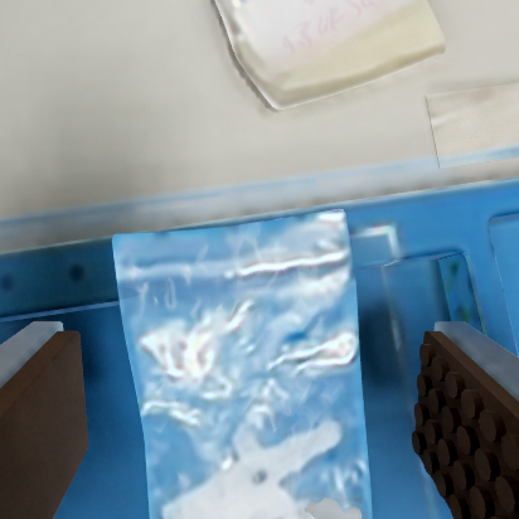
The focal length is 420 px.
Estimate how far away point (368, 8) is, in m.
0.088
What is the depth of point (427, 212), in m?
0.076
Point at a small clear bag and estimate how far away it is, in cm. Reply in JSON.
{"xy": [266, 478], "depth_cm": 7.4}
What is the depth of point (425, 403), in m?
0.063
